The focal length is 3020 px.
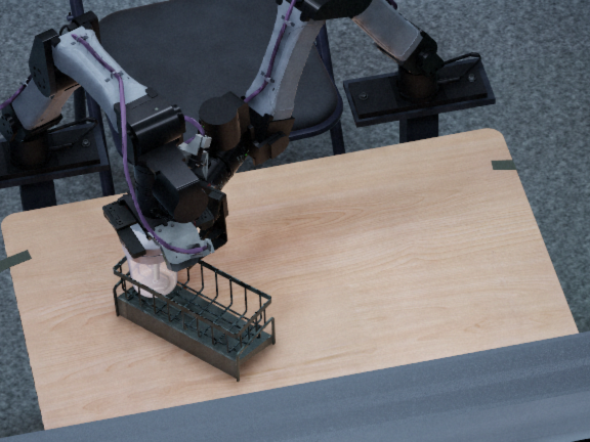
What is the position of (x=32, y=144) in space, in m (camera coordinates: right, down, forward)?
(-0.404, -0.117, 4.647)

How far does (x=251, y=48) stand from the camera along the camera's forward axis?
201.81 inches

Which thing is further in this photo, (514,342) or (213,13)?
(213,13)

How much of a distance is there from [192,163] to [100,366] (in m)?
0.336

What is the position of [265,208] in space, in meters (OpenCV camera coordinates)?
(-0.045, -0.020, 4.650)

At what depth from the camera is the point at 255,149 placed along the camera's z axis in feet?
14.738

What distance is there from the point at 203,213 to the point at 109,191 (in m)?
0.904

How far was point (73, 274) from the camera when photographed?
14.982ft

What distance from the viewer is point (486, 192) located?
183.38 inches

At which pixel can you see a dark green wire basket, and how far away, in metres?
(230, 344), 4.418 metres

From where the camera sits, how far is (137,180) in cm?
423.4

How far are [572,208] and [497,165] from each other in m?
0.790

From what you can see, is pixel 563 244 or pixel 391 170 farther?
pixel 563 244

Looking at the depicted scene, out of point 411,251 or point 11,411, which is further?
point 11,411

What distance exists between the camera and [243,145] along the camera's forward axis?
4490 millimetres

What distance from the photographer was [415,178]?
468.4 cm

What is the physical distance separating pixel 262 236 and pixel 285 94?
24.9 centimetres

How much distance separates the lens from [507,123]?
561.5 cm
